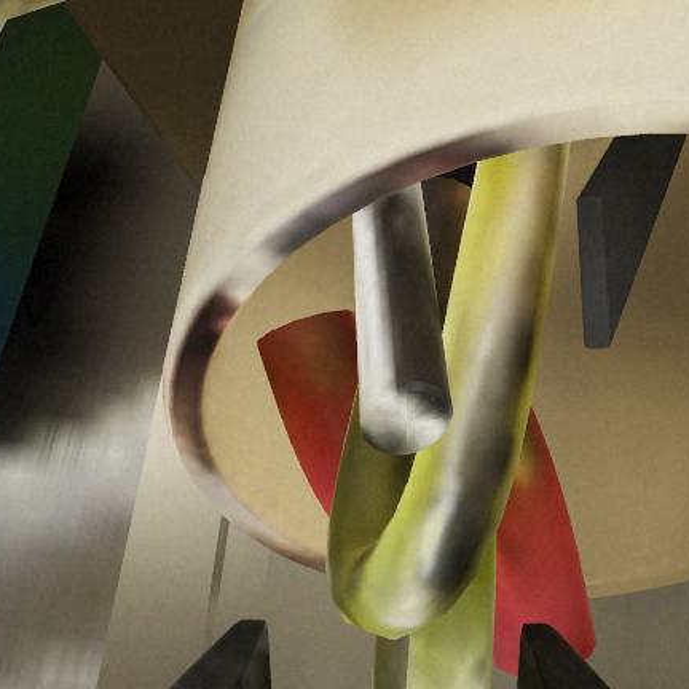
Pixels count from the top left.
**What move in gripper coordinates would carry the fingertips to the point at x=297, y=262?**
left by 15mm / up by 24mm / forward by 59mm

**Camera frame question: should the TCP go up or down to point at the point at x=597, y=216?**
up

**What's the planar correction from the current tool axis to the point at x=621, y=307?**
right by 24mm / up by 33mm

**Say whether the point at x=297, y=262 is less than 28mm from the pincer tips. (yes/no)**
no

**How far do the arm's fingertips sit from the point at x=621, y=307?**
46mm

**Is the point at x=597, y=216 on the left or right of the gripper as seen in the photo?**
right

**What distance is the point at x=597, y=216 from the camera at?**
111mm

